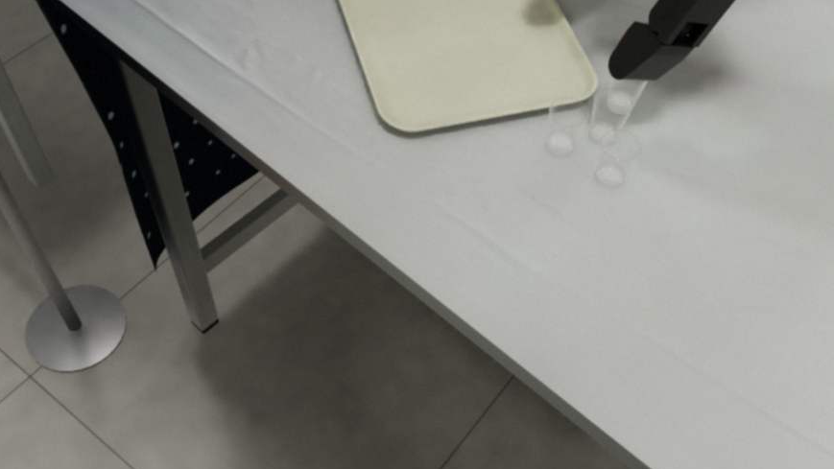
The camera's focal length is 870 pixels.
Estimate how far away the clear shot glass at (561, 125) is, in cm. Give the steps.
Physical size: about 5.0 cm
Opposite edges: (549, 151), (575, 98)
Size in pixels = sqrt((575 - 549)^2 + (151 - 98)^2) = 59 px
Distance = focal length * physical size / size in pixels = 870 * 5.0 / 59 = 73.7 cm
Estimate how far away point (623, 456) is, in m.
0.609
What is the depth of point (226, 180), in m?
1.351
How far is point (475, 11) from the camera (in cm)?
84.8
